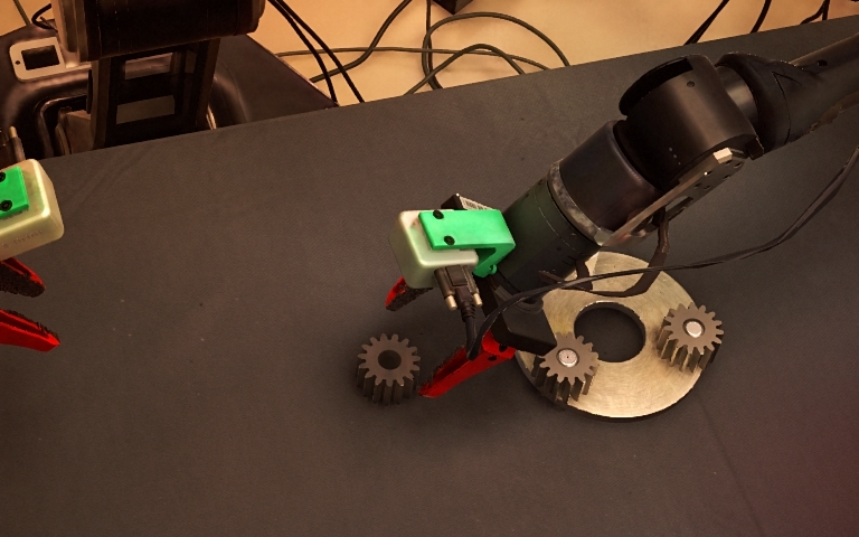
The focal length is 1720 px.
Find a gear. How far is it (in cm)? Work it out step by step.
Position in the image: (581, 374)
Opposite edges: (552, 401), (574, 340)
Size in pixels = sqrt((574 - 552)**2 + (401 - 340)**2) = 65 px
Real size ~ 4.4 cm
Distance = focal length * real size / size in pixels = 1720 * 4.4 / 65 = 116.4 cm
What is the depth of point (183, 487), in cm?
110.2
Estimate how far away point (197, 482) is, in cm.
110.5
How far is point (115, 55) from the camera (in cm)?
157.4
